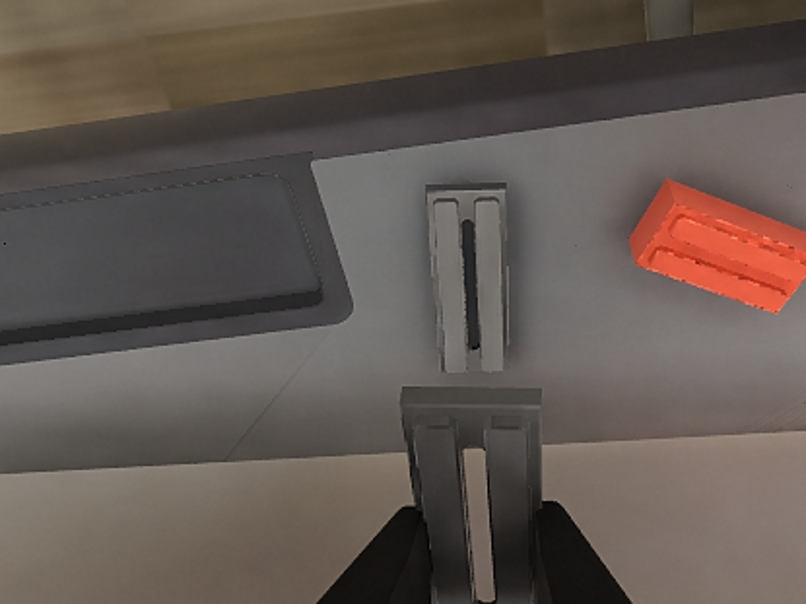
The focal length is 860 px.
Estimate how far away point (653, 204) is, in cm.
17.2
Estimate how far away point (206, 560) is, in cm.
18.8
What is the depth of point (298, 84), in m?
0.82
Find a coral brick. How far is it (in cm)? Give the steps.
Location: (678, 214)
Endpoints: (641, 217), (803, 280)
Span in the image = sqrt((803 - 641)**2 + (280 - 217)**2) = 174 px
Actual span ~ 3.4 cm
Depth = focal length * actual span / span in the image = 860 * 3.4 / 174 = 16.8 cm
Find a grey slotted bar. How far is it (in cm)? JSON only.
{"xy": [441, 490], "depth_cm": 10.1}
